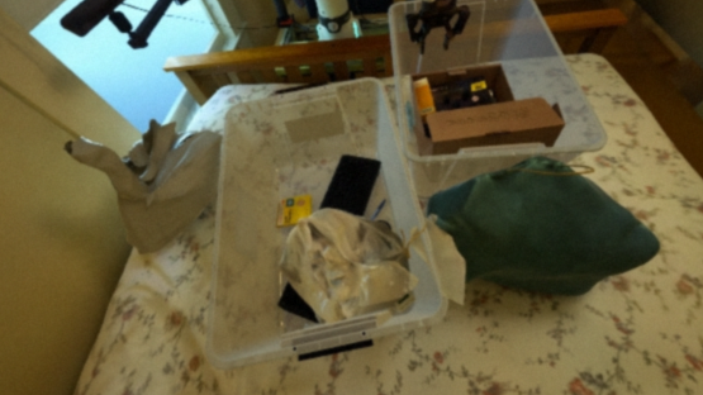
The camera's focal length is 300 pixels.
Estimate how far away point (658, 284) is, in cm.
61.8
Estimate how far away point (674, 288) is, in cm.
61.1
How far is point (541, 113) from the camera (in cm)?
64.6
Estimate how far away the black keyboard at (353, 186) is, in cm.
88.6
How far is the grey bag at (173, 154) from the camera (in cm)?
69.6
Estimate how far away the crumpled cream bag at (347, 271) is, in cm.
60.5
